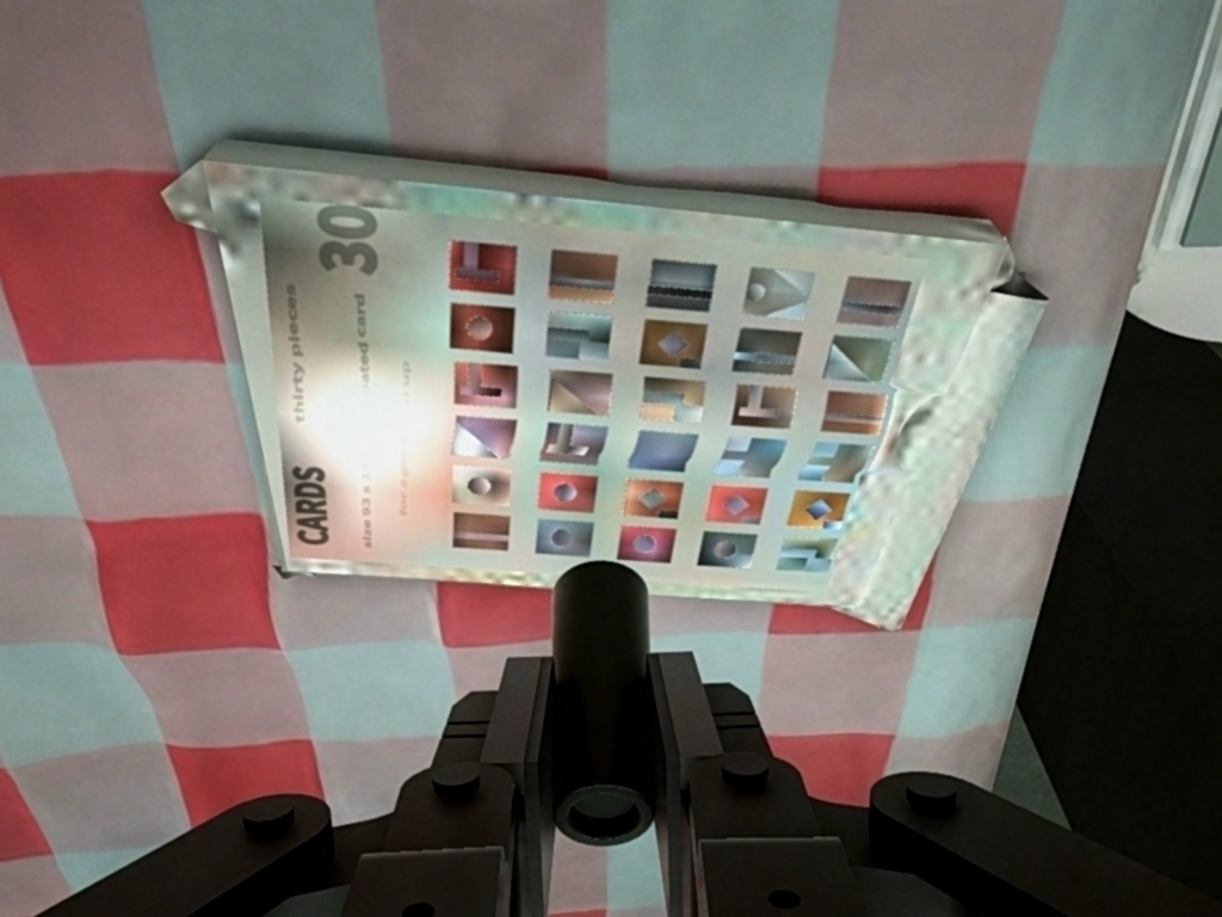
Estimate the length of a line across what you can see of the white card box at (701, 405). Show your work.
Physical size ≈ 15.5 cm
Endpoints: (243, 357), (986, 436)
Apparent size = √((986 − 243)² + (436 − 357)²) = 747 px
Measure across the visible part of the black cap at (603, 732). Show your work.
Physical size ≈ 4.5 cm
Endpoints: (602, 560), (604, 846)
Apparent size = √((604 − 602)² + (846 − 560)²) = 286 px
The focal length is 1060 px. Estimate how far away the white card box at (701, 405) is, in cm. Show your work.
Depth = focal length × physical size ÷ apparent size = 1060 × 15.5 ÷ 747 = 22.0 cm
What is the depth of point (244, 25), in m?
0.19
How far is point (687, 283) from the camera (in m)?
0.20
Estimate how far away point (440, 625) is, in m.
0.26
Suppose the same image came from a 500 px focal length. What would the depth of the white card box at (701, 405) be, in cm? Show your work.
Depth = focal length × physical size ÷ apparent size = 500 × 15.5 ÷ 747 = 10.4 cm
